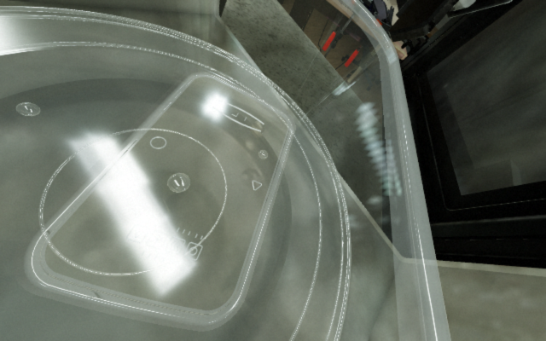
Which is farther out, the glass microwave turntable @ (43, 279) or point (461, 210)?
Point (461, 210)
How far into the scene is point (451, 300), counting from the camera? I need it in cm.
10.4 cm
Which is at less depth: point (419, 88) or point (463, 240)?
Point (463, 240)
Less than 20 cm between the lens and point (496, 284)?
Yes
